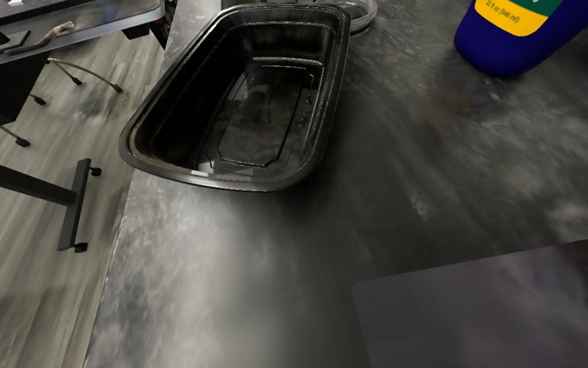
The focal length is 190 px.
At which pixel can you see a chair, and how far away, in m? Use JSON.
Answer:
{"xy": [119, 89], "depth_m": 1.706}

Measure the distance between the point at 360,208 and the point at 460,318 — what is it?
632 millimetres

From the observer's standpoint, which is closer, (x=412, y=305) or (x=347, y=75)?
(x=347, y=75)

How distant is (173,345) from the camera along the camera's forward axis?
0.399 ft

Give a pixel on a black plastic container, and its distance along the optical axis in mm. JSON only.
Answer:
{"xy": [275, 102], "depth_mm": 210}

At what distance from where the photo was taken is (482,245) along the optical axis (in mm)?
130

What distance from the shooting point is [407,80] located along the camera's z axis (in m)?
0.208

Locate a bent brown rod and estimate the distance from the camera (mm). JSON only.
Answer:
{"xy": [15, 50], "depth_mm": 343}

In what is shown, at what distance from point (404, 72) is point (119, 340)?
1.129ft

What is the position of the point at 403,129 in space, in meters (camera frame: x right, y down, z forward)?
(0.104, -0.052, 0.180)

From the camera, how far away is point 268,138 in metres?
0.188

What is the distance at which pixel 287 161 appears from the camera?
0.576 feet

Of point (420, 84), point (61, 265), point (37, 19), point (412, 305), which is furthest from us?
point (61, 265)

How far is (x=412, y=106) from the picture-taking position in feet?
0.627

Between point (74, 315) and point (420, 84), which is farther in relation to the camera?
point (74, 315)

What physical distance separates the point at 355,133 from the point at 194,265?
0.585 ft

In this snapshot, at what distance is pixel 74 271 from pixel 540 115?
175.2 cm

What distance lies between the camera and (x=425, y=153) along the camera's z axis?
0.544 ft

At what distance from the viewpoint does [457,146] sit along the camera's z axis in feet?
0.544

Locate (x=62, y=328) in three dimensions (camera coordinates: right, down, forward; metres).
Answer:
(-1.121, 0.698, 0.918)
